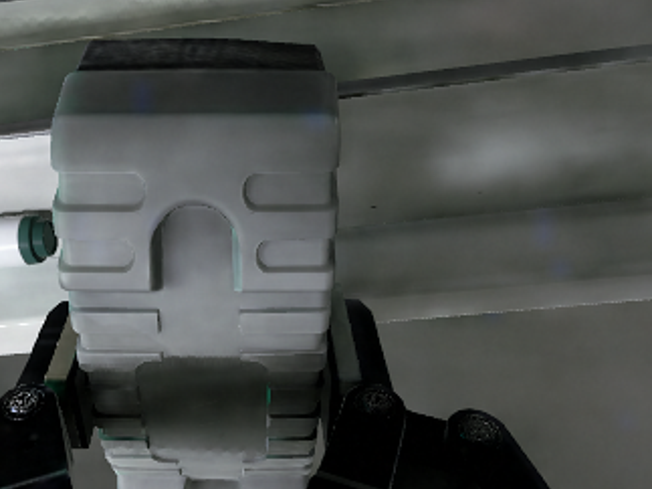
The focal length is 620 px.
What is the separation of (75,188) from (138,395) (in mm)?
50

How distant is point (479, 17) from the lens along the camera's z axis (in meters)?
0.754

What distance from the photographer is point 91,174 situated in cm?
11.1

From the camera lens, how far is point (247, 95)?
11.7 cm

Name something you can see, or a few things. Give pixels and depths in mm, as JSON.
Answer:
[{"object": "grey whiteboard eraser", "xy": [225, 140], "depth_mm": 112}]

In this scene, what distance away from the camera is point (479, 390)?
508 mm

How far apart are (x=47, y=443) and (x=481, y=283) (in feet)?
0.482

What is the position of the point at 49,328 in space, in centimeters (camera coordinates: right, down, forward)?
(-6.6, 2.0, 14.3)

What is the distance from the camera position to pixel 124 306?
0.122 meters

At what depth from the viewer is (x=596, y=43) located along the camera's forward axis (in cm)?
71.8

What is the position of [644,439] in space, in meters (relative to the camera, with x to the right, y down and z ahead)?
(0.220, 0.135, 0.487)

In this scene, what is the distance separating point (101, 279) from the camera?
114 millimetres

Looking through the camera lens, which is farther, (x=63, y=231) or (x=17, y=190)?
(x=17, y=190)

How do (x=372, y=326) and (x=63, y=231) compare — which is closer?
(x=63, y=231)

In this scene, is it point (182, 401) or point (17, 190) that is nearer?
point (182, 401)

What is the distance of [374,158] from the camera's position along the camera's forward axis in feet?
0.644

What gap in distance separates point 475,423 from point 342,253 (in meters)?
0.105
